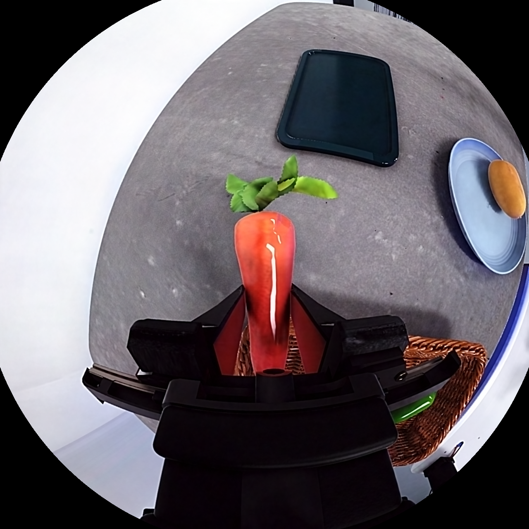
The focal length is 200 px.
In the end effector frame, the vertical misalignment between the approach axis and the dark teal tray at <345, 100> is 21 cm up.
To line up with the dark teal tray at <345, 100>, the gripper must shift right.
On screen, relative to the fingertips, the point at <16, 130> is higher.
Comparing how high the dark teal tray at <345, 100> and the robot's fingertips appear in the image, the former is higher.
